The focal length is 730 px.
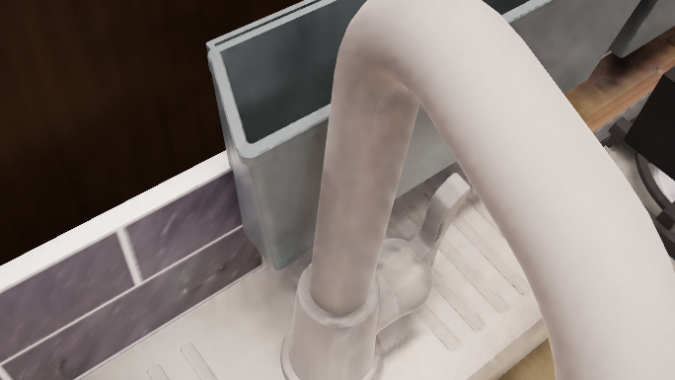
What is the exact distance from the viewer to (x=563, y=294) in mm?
125

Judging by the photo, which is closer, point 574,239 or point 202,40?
point 574,239

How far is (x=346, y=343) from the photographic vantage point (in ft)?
1.01

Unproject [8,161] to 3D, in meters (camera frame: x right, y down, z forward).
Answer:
(-0.186, -0.016, 0.432)

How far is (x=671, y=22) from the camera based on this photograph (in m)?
0.45

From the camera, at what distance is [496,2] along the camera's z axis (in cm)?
34.6

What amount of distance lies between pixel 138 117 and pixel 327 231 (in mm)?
258

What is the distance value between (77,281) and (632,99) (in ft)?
1.22

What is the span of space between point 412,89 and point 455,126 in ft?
0.06

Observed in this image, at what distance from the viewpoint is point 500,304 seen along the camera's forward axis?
38.8 centimetres

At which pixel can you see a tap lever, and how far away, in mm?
[406,278], 328 mm

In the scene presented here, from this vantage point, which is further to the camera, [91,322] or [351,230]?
[91,322]

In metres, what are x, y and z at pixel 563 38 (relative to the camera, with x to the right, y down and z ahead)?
(0.107, -0.072, 0.341)

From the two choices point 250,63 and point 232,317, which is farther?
point 232,317

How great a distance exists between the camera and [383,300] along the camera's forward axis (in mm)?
323

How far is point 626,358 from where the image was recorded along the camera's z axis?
0.12 m

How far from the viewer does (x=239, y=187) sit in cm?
30.3

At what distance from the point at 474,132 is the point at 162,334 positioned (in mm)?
266
